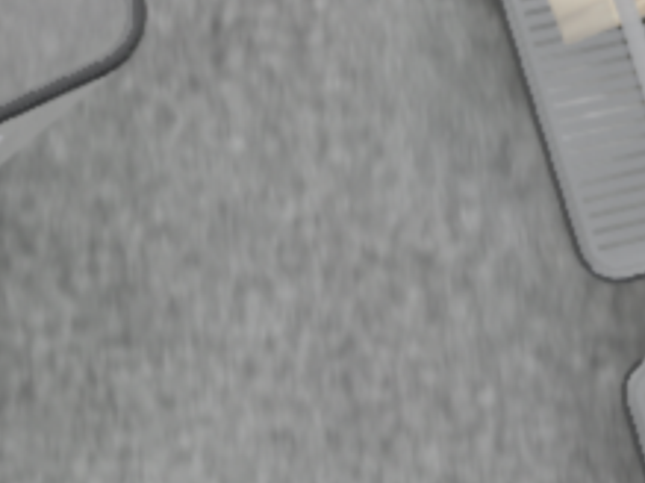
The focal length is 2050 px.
Q1. Give me the range from the camera to the spot at (410,110). Use cm.
A1. 38.1

Q2. Give the 3D distance separating the spot at (608,328) and the spot at (410,110). Use cm.
A2. 5.3

Q3. The spot at (522,331) and the spot at (337,134): distance? Use cm.
A3. 4.9

Q4. Determine whether the spot at (66,213) is positioned at a distance of less than 90cm from the camera.
A4. Yep.

Q5. What's the distance between the spot at (402,334) and the spot at (66,213)? Use cm.
A5. 6.4

Q6. What's the range from the camera to the spot at (337,134)? Use cm.
A6. 37.6

Q7. Camera-to-spot at (522,331) range? Use cm.
A7. 37.5

